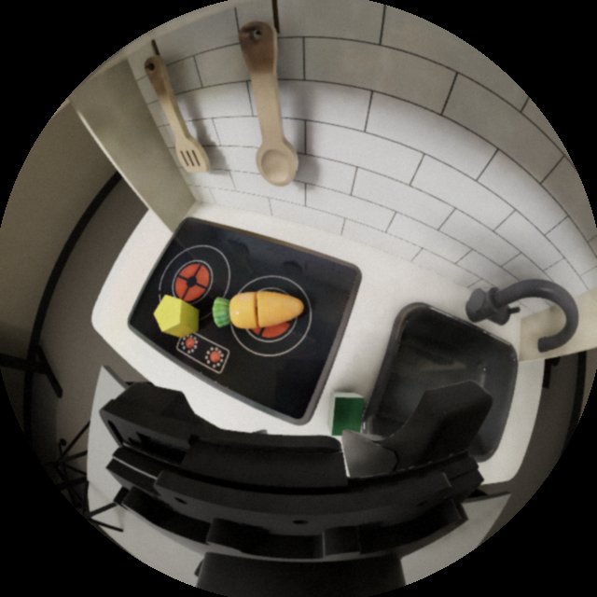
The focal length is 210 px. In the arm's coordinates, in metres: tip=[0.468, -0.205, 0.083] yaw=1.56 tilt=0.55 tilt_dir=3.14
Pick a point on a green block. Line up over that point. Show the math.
Green block: pixel (346, 412)
Where the gripper would land: (305, 416)
Offset right in the image ≈ 0.036 m
Offset up in the image ≈ 0.010 m
Image right, in the arm's axes = (cos(yaw), sin(yaw)) = (cos(1.56), sin(1.56)) = (0.011, 1.000)
Image up, in the arm's axes = (-sin(yaw), cos(yaw)) = (-1.000, 0.011)
Move = offset right × image right + offset up × image up = 0.036 × (0.011, 1.000) + 0.010 × (-1.000, 0.011) = (-0.010, 0.036) m
Target = tip + move = (0.468, -0.205) + (-0.010, 0.036) = (0.458, -0.169) m
Length of the move = √((-0.010)² + 0.036²) = 0.037 m
Lined up to begin with (within 0.02 m)? 0.037 ≥ 0.02, so no
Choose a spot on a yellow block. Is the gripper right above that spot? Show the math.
Yellow block: pixel (168, 315)
Where the gripper would land: (305, 416)
Offset right in the image ≈ -0.139 m
Offset up in the image ≈ 0.096 m
Image right, in the arm's axes = (cos(yaw), sin(yaw)) = (cos(1.56), sin(1.56)) = (0.011, 1.000)
Image up, in the arm's axes = (-sin(yaw), cos(yaw)) = (-1.000, 0.011)
Move = offset right × image right + offset up × image up = -0.139 × (0.011, 1.000) + 0.096 × (-1.000, 0.011) = (-0.098, -0.138) m
Target = tip + move = (0.468, -0.205) + (-0.098, -0.138) = (0.370, -0.343) m
Length of the move = √((-0.098)² + (-0.138)²) = 0.169 m
Lined up (within 0.02 m)? 0.169 ≥ 0.02, so no
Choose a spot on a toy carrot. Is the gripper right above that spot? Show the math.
Toy carrot: pixel (281, 303)
Where the gripper would land: (305, 416)
Offset right in the image ≈ -0.022 m
Offset up in the image ≈ 0.111 m
Image right, in the arm's axes = (cos(yaw), sin(yaw)) = (cos(1.56), sin(1.56)) = (0.011, 1.000)
Image up, in the arm's axes = (-sin(yaw), cos(yaw)) = (-1.000, 0.011)
Move = offset right × image right + offset up × image up = -0.022 × (0.011, 1.000) + 0.111 × (-1.000, 0.011) = (-0.111, -0.021) m
Target = tip + move = (0.468, -0.205) + (-0.111, -0.021) = (0.357, -0.226) m
Length of the move = √((-0.111)² + (-0.021)²) = 0.113 m
Lined up (within 0.02 m)? 0.113 ≥ 0.02, so no
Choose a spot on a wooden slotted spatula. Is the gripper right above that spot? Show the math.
Wooden slotted spatula: pixel (196, 156)
Where the gripper would land: (305, 416)
Offset right in the image ≈ -0.114 m
Offset up in the image ≈ 0.253 m
Image right, in the arm's axes = (cos(yaw), sin(yaw)) = (cos(1.56), sin(1.56)) = (0.011, 1.000)
Image up, in the arm's axes = (-sin(yaw), cos(yaw)) = (-1.000, 0.011)
Move = offset right × image right + offset up × image up = -0.114 × (0.011, 1.000) + 0.253 × (-1.000, 0.011) = (-0.254, -0.111) m
Target = tip + move = (0.468, -0.205) + (-0.254, -0.111) = (0.214, -0.316) m
Length of the move = √((-0.254)² + (-0.111)²) = 0.277 m
Lined up (within 0.02 m)? 0.277 ≥ 0.02, so no
